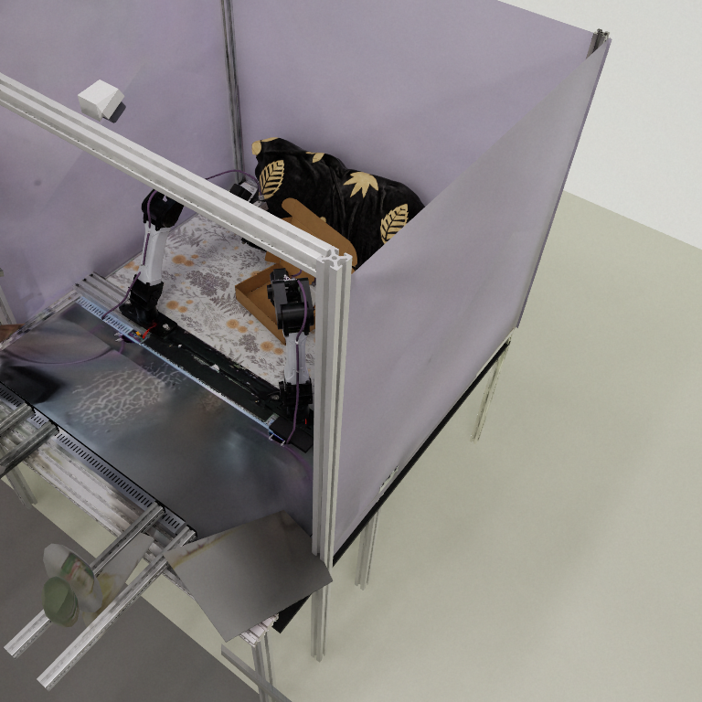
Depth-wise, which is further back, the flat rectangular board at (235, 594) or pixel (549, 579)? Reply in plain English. Farther: pixel (549, 579)
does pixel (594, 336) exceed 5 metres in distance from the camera no
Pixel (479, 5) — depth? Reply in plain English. Estimated at 1.87 metres.
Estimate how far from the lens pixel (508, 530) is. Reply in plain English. Roughly 2.74 metres from the viewpoint.
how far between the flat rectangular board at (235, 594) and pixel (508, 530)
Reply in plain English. Just about 1.33 metres.
